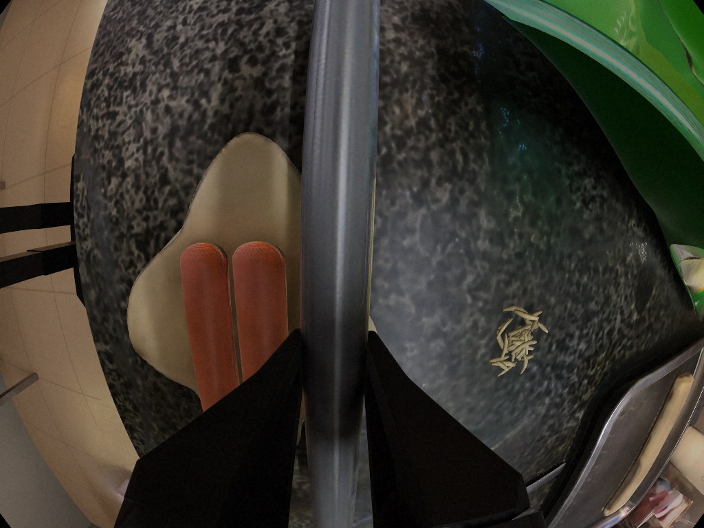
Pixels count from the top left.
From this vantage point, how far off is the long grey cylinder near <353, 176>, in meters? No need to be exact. About 0.08 metres.
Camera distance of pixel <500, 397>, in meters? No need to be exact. About 0.17 metres.
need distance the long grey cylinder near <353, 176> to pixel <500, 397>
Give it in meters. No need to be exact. About 0.17 metres.
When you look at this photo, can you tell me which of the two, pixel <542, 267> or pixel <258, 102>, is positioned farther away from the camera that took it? Pixel <542, 267>.
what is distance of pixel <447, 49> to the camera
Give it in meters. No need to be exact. About 0.13 metres.
